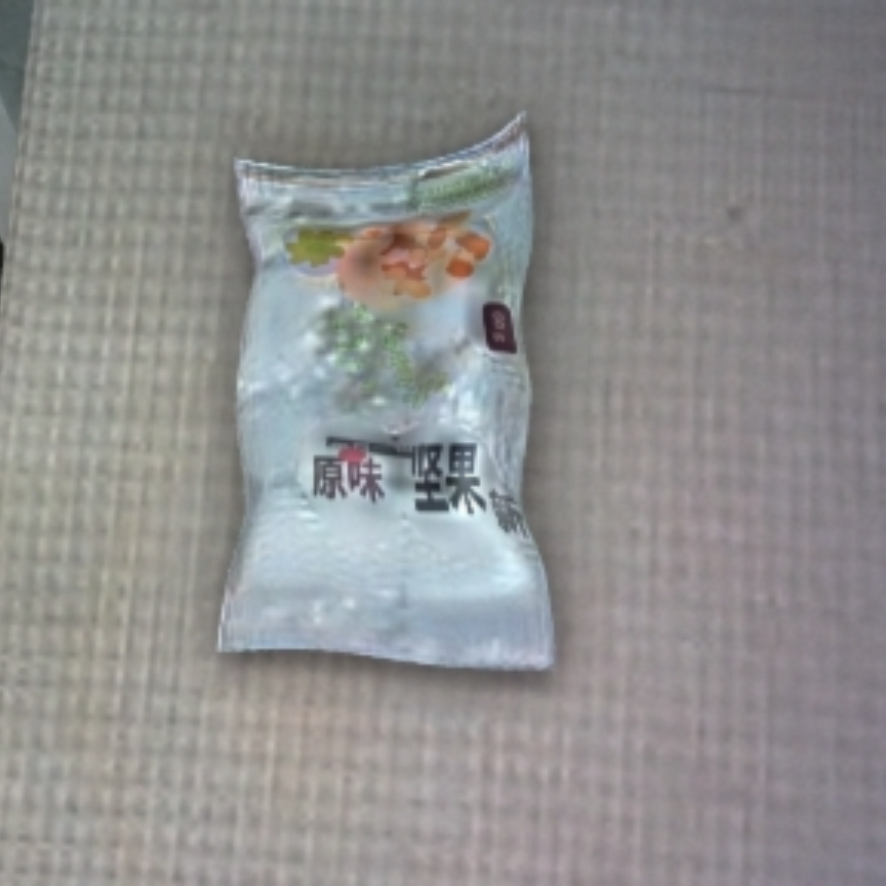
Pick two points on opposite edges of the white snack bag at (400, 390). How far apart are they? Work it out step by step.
True span ~ 10.7 cm
Endpoints: (237, 390), (532, 390)
Span in pixels = 532 - 237 = 295 px
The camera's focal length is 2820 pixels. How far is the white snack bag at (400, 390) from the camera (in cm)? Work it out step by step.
Depth = focal length * true span / span in pixels = 2820 * 10.7 / 295 = 102.3 cm
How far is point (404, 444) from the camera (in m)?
1.007
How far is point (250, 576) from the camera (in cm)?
101.9
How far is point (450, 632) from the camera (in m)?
0.999
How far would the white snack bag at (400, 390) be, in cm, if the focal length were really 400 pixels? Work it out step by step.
Depth = focal length * true span / span in pixels = 400 * 10.7 / 295 = 14.5 cm
